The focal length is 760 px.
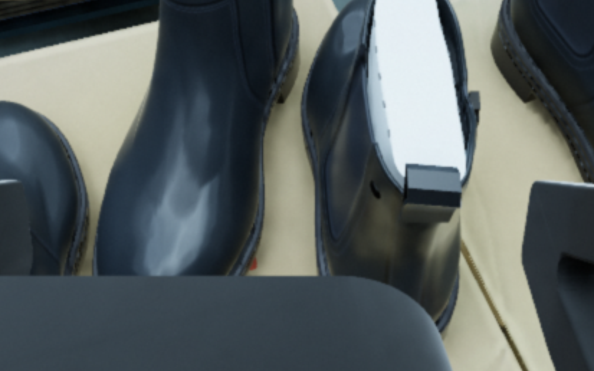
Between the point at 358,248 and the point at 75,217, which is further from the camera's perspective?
the point at 75,217

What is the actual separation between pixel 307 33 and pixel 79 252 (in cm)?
22.3

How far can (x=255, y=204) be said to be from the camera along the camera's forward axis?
0.412 meters

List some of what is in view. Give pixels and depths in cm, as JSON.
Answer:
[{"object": "black leather boot", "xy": [207, 168], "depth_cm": 39.4}]

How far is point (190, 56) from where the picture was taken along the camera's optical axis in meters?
0.385

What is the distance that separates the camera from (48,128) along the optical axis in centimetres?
43.8

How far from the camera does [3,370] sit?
3.5cm

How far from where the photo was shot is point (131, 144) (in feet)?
1.360

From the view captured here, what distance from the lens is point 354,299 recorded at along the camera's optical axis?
0.124 feet

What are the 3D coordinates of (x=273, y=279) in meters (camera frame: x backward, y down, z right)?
(-0.039, 0.005, -0.001)

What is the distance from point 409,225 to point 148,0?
509 mm

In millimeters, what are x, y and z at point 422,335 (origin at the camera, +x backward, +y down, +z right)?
(-37, 7, 6)

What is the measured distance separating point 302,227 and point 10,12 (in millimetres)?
425

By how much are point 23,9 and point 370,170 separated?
0.528 meters

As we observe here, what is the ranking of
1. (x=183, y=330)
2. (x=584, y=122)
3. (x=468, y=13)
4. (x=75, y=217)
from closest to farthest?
1. (x=183, y=330)
2. (x=75, y=217)
3. (x=584, y=122)
4. (x=468, y=13)

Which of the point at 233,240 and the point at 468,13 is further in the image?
the point at 468,13

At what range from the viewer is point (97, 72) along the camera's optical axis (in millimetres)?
513

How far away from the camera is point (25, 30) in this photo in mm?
710
